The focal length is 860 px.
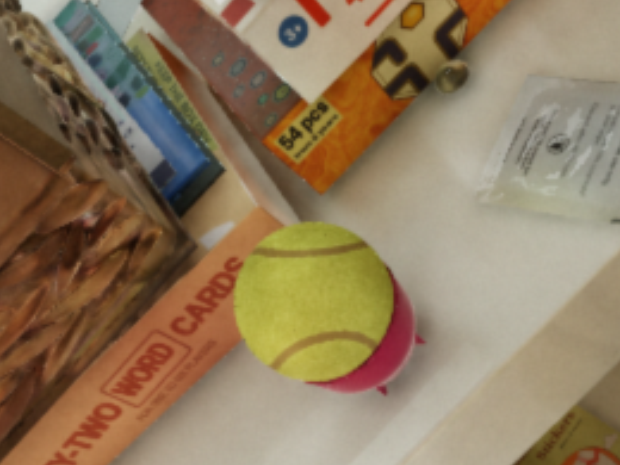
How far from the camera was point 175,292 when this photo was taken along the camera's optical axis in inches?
15.66

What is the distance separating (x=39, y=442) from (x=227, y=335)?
10.5 cm

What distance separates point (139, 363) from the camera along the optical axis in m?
0.415

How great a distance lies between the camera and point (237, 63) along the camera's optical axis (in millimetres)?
458

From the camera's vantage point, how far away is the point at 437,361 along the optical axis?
1.169 ft

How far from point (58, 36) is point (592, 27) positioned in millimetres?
355

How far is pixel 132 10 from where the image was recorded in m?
0.554

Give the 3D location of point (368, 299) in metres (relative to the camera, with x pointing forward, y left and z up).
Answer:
(0.319, -0.022, -0.025)

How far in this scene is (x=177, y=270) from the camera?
399 millimetres

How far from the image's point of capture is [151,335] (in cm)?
40.7

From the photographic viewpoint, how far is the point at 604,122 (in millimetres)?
361

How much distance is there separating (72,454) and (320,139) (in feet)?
0.659

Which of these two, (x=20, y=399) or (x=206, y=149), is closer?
(x=20, y=399)

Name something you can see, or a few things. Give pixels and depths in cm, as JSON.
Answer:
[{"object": "blue book", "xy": [91, 39], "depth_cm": 56.0}, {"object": "yellow green ball", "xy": [318, 306], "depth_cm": 31.2}, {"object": "pink cup", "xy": [401, 351], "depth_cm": 34.3}, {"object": "wipe sachet", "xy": [537, 153], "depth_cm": 37.3}]

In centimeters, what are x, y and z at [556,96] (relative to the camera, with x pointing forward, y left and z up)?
(38.4, -11.0, 6.0)

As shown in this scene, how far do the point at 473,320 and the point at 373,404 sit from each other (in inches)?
2.21

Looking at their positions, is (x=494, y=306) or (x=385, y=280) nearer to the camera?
(x=385, y=280)

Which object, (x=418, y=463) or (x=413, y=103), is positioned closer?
(x=418, y=463)
